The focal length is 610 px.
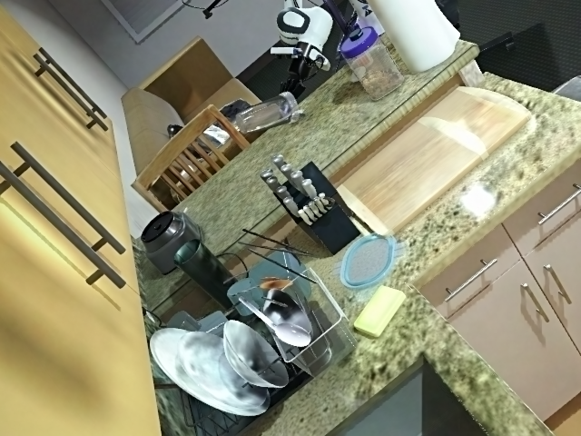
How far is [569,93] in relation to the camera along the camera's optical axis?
1.786 m

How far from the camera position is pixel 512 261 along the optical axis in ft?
4.796

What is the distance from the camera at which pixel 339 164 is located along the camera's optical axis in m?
1.693

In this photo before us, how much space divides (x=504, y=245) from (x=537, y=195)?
13.8 centimetres

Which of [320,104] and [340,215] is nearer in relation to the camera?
[340,215]

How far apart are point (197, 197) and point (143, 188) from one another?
1.283 feet

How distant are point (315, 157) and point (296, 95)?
332 millimetres

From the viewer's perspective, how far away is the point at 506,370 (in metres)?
1.612

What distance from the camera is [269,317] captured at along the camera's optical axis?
1304mm

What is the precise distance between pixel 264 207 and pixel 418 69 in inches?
23.31

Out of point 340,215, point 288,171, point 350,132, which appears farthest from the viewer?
point 350,132

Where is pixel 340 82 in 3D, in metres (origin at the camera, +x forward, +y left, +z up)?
(2.027, -0.168, 0.453)

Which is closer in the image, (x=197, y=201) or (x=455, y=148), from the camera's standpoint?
(x=455, y=148)

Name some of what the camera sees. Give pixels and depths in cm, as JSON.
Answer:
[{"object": "cutting board", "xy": [402, 185], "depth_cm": 157.1}, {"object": "wooden chair", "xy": [172, 144], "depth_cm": 243.4}, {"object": "clear jar", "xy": [375, 64], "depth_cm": 171.0}, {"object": "tall clear plastic container", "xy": [286, 102], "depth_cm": 194.2}, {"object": "knife block", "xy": [320, 222], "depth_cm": 151.9}]

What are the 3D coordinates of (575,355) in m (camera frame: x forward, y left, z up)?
(1.672, -0.784, -0.379)

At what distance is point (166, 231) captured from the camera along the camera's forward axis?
175.4 cm

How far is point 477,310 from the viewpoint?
1493 millimetres

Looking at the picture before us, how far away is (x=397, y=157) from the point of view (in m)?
1.678
